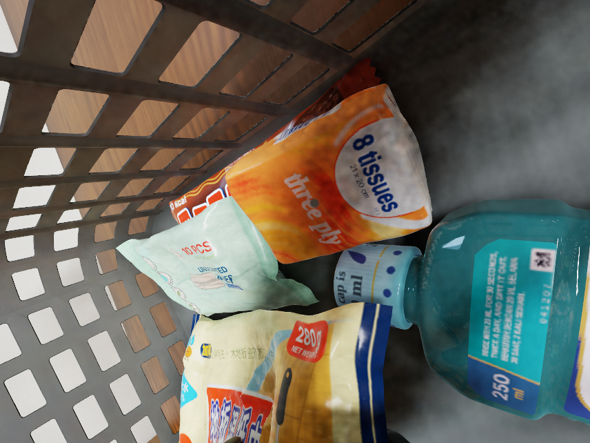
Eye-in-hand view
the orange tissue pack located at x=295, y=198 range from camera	12.7 centimetres
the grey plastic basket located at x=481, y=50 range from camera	11.2 centimetres
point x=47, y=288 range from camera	21.1 centimetres
